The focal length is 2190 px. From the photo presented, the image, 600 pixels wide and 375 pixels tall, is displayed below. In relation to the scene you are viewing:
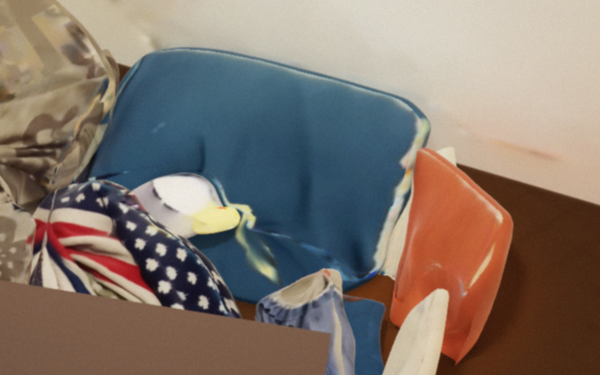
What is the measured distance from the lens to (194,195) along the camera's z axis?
3.331 m

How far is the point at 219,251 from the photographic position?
3.344 meters

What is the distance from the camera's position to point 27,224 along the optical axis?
3.232 metres

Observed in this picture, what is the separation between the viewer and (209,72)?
354.0 centimetres

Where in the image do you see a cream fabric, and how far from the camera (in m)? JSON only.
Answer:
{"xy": [409, 372], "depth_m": 3.029}

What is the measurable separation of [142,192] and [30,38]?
0.334 m

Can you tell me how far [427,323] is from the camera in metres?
3.083

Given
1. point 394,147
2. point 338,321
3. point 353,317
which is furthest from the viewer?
point 394,147

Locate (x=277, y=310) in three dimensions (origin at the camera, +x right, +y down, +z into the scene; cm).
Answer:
(-3.2, 17.4, 310.3)

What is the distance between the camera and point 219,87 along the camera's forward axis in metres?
3.510

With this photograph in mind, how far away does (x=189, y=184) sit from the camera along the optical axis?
10.991 ft

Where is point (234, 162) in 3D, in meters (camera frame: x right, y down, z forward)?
(-0.101, -0.039, 3.402)

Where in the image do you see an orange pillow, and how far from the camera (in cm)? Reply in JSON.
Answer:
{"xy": [464, 226], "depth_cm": 329.0}

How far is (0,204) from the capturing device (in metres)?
3.225

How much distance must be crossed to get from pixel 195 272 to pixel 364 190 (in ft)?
1.233

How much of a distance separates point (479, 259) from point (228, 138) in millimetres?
472

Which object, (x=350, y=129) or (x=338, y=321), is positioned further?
(x=350, y=129)

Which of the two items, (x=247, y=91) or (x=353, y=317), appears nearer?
(x=353, y=317)

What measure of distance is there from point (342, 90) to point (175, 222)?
39.8 cm
